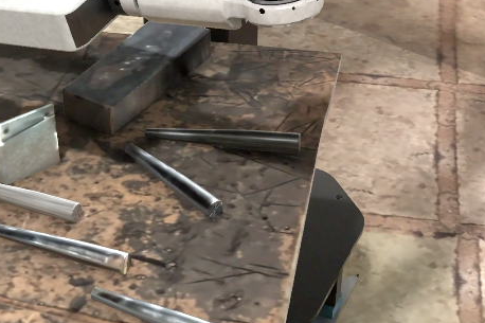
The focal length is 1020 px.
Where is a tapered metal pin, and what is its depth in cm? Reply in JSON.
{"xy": [246, 139], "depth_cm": 111.8}
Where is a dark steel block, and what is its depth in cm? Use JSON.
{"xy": [171, 60], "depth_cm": 122.1}
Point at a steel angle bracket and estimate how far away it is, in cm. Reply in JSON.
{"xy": [21, 159], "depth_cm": 107.8}
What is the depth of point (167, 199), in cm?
106.1
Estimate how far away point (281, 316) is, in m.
0.921
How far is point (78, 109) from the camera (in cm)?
116.7
